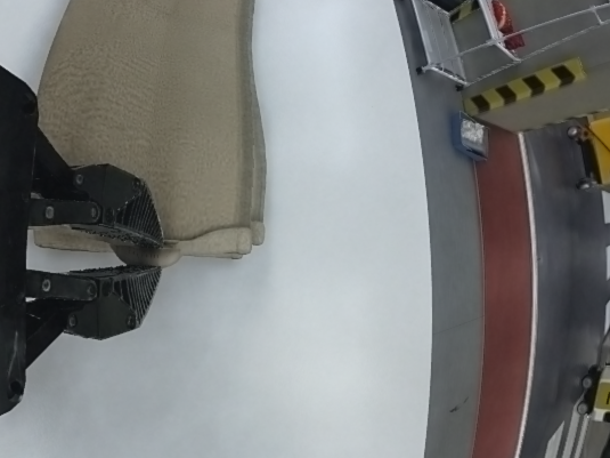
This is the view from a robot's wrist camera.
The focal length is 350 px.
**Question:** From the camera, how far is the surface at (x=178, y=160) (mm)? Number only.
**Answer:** 212

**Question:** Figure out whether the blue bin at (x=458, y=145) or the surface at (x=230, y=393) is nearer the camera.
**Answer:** surface at (x=230, y=393)

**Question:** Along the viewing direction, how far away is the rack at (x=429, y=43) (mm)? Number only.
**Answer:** 1677

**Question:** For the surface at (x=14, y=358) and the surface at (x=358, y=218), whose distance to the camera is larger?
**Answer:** surface at (x=358, y=218)

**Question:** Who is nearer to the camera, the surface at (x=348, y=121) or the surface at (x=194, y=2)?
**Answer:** surface at (x=194, y=2)

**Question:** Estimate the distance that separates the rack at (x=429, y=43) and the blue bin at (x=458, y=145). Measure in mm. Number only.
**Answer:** 588

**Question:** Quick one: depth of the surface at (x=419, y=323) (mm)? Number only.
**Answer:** 388

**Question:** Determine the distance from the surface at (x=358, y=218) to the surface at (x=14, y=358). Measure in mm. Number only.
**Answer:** 319

